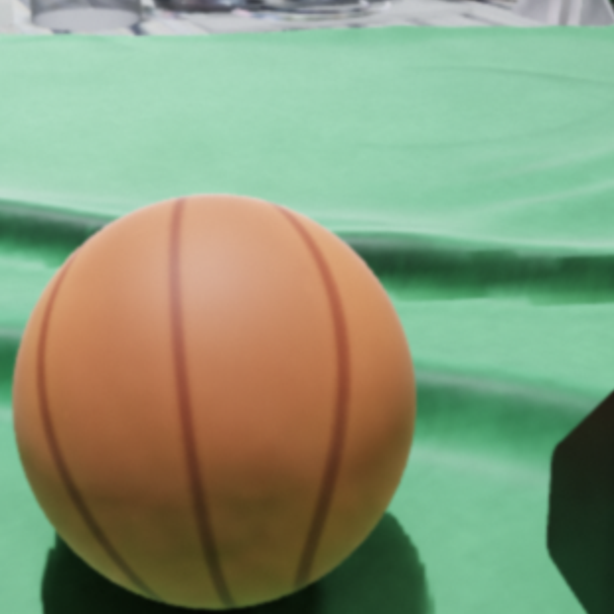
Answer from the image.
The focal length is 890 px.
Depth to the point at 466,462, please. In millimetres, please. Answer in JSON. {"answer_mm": 173}
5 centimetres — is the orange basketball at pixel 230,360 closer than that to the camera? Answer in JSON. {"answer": false}
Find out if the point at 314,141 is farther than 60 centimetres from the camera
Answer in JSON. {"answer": false}
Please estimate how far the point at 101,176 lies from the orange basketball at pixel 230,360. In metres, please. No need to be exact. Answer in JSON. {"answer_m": 0.19}
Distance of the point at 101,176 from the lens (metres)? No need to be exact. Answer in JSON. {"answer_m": 0.28}
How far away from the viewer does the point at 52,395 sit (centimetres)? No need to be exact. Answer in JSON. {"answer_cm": 11}
